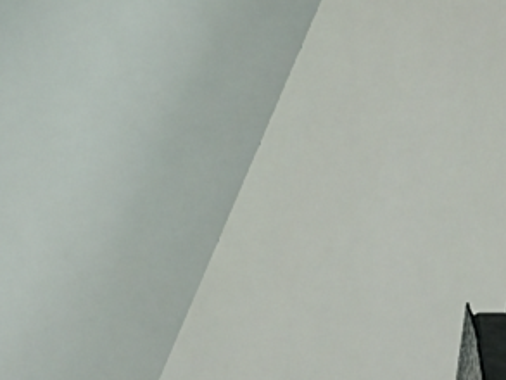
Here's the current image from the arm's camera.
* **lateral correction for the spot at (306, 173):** right
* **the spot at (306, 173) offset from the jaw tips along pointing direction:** 22.1 cm
